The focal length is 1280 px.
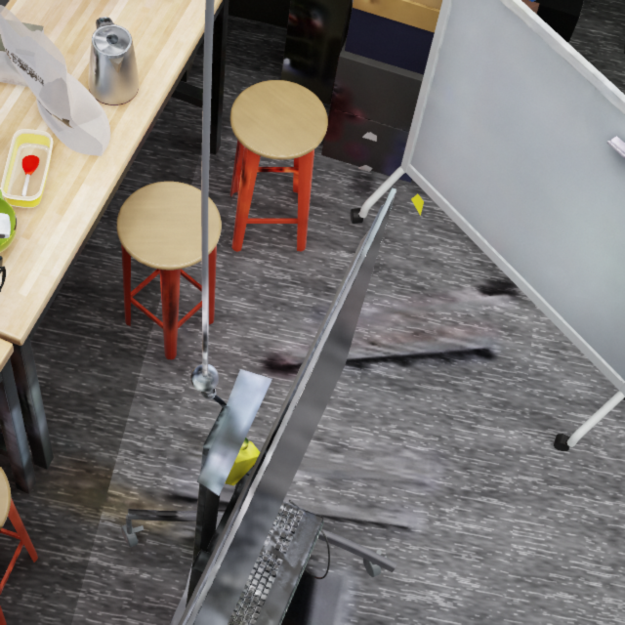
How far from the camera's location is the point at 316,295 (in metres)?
4.816

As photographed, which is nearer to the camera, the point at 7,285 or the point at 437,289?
the point at 7,285

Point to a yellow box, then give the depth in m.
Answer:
(28, 138), 3.822 m

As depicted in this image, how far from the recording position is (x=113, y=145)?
387.9 centimetres

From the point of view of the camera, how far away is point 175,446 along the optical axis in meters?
4.461

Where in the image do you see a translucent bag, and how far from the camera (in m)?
(40,61), 3.569 m

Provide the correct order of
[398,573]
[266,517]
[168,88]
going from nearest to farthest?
[266,517] < [168,88] < [398,573]

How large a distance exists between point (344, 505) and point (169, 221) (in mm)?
1151

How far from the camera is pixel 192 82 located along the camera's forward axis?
17.257ft

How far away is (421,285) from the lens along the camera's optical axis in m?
4.881

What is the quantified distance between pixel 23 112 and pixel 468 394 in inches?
73.75

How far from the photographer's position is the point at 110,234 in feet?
15.952

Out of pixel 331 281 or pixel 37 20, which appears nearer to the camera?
pixel 37 20

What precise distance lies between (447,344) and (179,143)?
4.420 ft

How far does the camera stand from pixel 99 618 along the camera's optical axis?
414.2 centimetres

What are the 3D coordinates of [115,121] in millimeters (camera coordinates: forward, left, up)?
(3923, 603, 585)

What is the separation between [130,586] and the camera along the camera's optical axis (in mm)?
4204

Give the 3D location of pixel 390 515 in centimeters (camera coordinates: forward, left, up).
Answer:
(441.2, -26.8, -69.8)

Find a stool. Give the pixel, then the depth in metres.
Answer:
(169, 247), 4.094 metres

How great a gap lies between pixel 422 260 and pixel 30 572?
1.865m

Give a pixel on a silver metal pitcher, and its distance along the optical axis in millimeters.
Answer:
(104,73), 3835 millimeters
